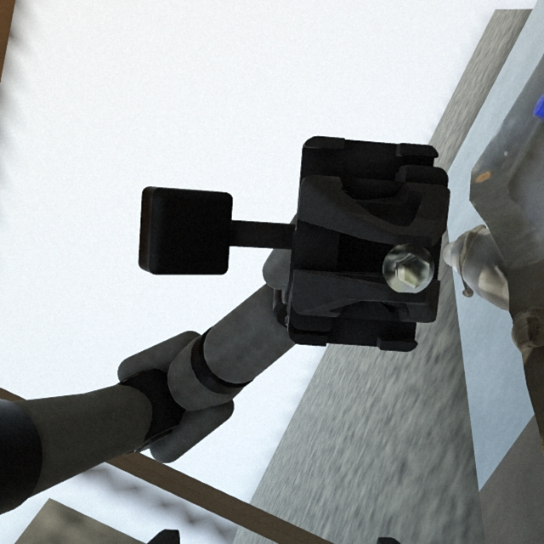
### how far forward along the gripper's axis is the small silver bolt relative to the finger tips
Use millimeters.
119

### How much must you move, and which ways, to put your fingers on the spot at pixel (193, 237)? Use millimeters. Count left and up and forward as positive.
(46, 3, 211)

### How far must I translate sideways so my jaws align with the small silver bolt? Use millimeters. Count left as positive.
-43

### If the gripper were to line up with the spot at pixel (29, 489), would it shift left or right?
left

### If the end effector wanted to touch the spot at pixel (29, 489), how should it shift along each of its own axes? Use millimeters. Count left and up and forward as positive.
(194, -221, 316)

